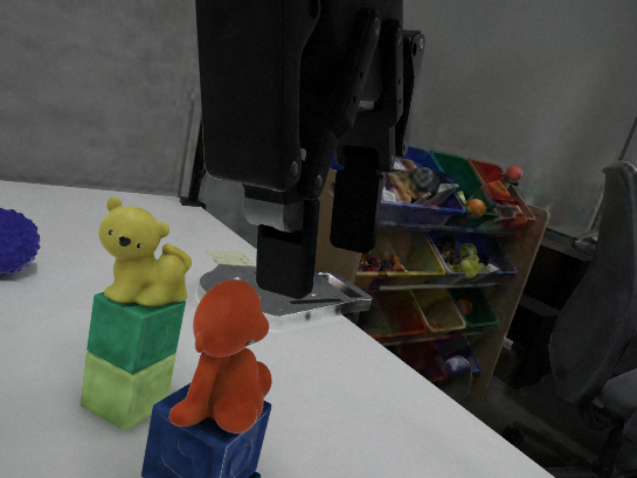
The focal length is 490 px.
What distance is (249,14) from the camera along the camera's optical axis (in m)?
0.125

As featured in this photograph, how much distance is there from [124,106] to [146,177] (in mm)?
171

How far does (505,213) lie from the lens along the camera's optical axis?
64.02 inches

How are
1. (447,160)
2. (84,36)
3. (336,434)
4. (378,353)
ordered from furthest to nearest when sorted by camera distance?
(447,160) > (84,36) > (378,353) > (336,434)

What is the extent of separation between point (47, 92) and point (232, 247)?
51.6cm

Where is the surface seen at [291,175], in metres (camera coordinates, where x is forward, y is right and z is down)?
(0.143, -0.008, -0.018)

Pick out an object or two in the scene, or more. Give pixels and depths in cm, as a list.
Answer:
- yellow toy (132,242): 39.4 cm
- chair (607,281): 131.6 cm
- orange toy (223,385): 28.7 cm
- light green block (123,393): 41.3 cm

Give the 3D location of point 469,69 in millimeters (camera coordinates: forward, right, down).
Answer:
(1878, 577, -647)

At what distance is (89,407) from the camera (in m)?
0.431

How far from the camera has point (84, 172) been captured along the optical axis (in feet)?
3.733

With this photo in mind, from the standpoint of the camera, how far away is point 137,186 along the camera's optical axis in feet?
3.978

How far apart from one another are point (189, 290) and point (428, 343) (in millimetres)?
1310

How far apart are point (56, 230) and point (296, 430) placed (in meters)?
0.596

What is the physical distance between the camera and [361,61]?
0.163 metres

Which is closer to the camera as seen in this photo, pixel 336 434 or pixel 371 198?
pixel 371 198

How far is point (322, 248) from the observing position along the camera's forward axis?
4.566 feet

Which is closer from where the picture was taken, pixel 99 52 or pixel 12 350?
pixel 12 350

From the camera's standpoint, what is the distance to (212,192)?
4.757 feet
